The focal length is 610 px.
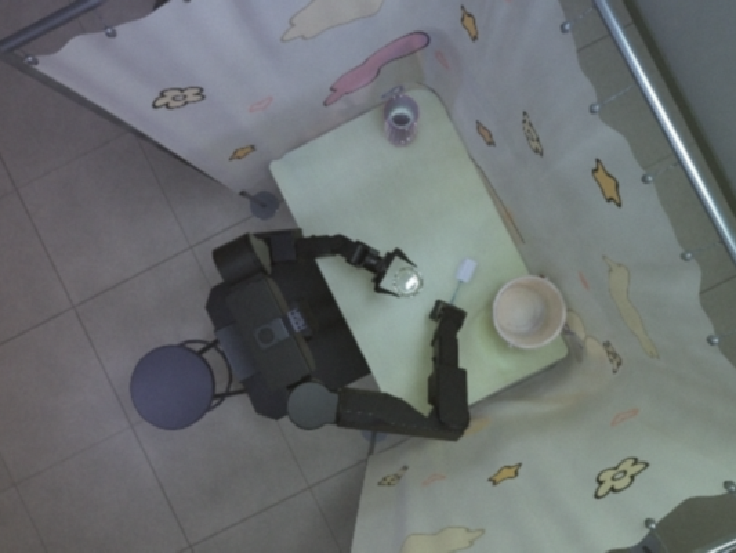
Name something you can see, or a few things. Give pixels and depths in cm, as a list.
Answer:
- white plastic bucket (522, 303): 196.3 cm
- translucent purple vase (402, 127): 178.3 cm

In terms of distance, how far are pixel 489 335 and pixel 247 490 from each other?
4.710ft

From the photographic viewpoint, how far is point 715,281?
265.7cm

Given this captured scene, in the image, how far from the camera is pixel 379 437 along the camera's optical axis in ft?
8.902

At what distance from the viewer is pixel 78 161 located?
9.212ft

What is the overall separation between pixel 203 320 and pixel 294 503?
918 millimetres

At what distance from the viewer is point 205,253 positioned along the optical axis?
9.098 ft

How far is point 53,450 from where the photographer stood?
2.797 m

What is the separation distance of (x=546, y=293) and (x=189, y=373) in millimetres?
1326

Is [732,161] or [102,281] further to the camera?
[102,281]

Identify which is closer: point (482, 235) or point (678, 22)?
point (482, 235)

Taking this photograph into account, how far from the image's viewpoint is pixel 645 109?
268.2cm

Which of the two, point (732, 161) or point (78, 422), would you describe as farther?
point (78, 422)

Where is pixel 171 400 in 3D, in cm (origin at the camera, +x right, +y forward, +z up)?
(-73.3, 230.2, -46.3)

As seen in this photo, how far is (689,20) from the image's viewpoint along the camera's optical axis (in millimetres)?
2340

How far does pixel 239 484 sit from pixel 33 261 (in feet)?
4.514

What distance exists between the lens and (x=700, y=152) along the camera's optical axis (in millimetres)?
2667

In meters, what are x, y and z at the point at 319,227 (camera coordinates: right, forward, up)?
(-0.158, 2.004, 0.160)
